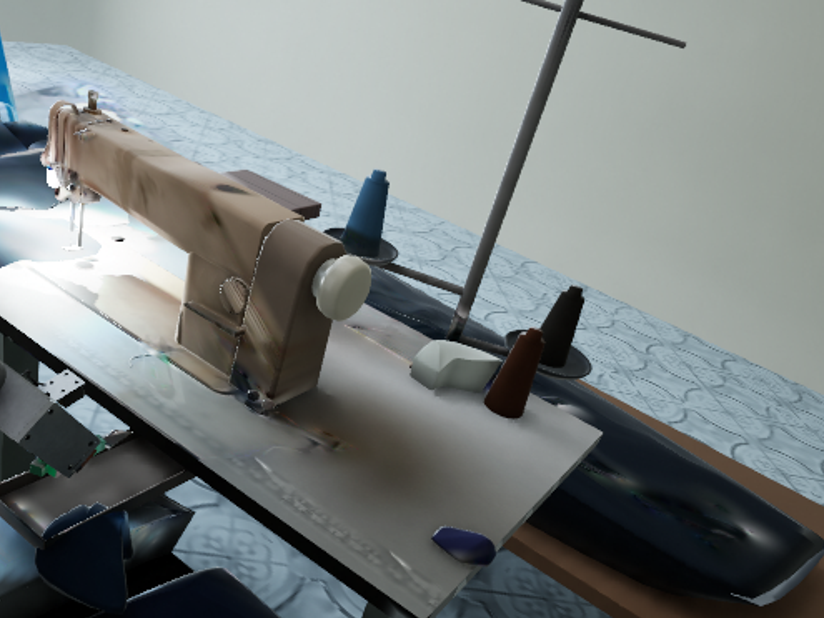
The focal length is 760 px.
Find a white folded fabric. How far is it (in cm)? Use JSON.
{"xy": [451, 372], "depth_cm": 109.6}
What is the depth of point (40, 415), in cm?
60.9
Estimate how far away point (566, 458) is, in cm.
102.3
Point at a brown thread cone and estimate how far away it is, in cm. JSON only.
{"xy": [525, 362], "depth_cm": 103.8}
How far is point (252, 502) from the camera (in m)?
0.796
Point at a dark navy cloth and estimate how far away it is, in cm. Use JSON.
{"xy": [79, 562], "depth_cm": 71.4}
